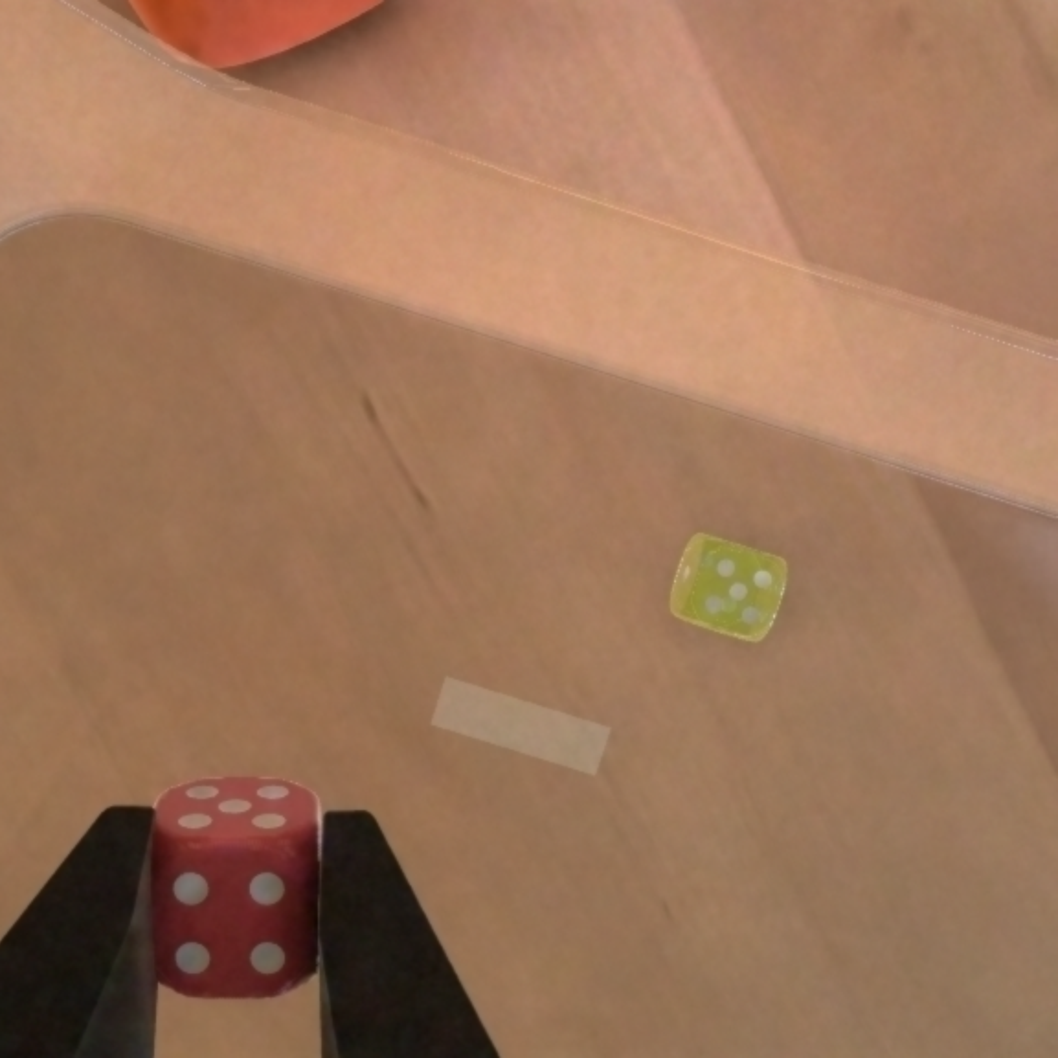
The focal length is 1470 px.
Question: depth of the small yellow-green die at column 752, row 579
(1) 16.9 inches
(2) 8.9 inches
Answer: 2

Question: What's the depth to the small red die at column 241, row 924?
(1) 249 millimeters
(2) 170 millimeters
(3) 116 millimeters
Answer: 3

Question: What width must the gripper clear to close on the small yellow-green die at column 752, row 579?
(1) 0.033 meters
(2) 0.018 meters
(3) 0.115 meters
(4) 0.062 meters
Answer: 2

